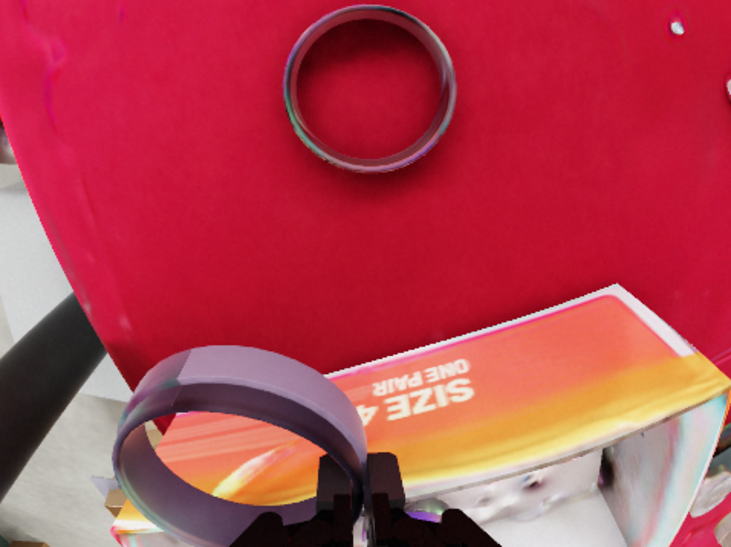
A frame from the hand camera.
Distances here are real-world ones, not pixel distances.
est. distance the point at x=127, y=526 to the point at x=172, y=226 = 153 mm
the metal ring located at x=274, y=384 z distance from camera = 95 mm
camera-to-point at x=320, y=284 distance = 218 mm
3D distance between the metal ring located at x=274, y=384 and the point at x=624, y=135 = 210 mm
